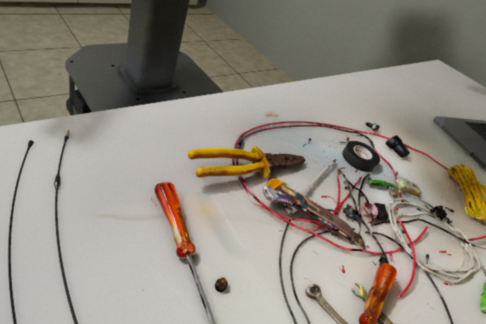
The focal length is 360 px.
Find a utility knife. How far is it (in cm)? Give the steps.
Position in the image: (273, 185)
Edge pixels: (265, 185), (353, 230)
Apparent size = √((353 − 265)² + (230 − 185)²) = 99 px
Physical size ≈ 14.7 cm
Distance = focal length × physical size ÷ apparent size = 360 × 14.7 ÷ 99 = 53.5 cm
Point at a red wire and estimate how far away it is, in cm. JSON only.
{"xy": [371, 143], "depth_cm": 73.1}
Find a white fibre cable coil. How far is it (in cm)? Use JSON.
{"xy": [454, 230], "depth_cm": 60.0}
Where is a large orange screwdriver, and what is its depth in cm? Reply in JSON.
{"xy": [176, 222], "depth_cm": 44.9}
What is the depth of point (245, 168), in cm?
54.8
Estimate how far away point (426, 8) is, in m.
1.76
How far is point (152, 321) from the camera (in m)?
0.37
